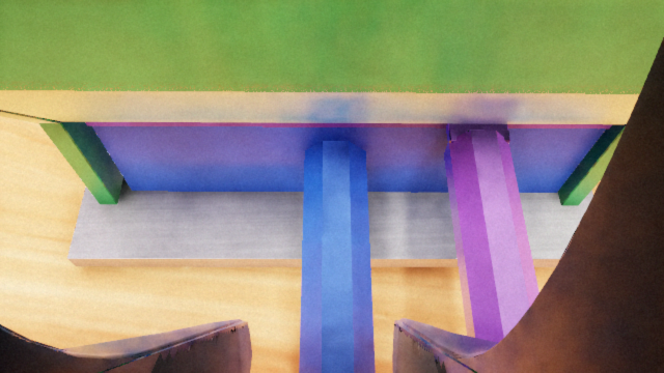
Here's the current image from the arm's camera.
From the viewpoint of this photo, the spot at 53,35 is 0.076 meters away.
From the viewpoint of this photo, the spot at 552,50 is 0.079 meters away.
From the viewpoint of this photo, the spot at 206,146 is 0.156 meters away.
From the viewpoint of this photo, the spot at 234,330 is 0.105 meters away.
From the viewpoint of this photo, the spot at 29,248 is 0.178 meters away.
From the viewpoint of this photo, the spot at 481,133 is 0.139 meters away.
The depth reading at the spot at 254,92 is 0.087 meters.
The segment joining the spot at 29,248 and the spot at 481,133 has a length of 0.148 meters.
